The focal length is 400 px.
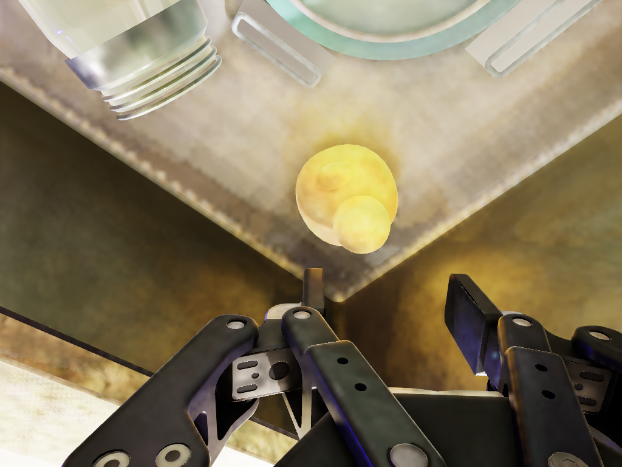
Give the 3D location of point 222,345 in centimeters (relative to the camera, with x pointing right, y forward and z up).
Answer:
(-2.2, 10.1, -2.8)

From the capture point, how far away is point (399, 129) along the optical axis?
0.26 m

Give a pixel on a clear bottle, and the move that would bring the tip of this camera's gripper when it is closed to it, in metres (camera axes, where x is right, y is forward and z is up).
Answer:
[116,50], offset (-0.110, 0.002, 0.099)

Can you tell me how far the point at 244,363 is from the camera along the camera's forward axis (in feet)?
0.35

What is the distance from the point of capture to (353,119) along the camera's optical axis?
10.19 inches

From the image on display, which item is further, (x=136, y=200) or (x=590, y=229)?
(x=136, y=200)

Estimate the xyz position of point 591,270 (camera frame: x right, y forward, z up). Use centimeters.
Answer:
(14.5, 20.9, -1.9)

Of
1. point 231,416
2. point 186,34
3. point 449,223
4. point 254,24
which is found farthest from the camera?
point 449,223

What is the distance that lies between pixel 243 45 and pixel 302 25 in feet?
0.13

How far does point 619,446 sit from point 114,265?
8.65 inches

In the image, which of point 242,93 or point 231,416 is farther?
point 242,93

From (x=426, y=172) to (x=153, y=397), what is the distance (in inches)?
9.51

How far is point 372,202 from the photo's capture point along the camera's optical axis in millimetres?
239

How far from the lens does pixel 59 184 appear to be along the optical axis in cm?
22.3

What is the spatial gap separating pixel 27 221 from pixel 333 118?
6.98 inches

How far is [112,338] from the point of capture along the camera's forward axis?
193 mm

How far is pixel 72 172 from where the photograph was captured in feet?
0.77

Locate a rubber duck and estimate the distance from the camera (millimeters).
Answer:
(353, 203), 238 millimeters

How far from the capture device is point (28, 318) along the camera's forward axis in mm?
172
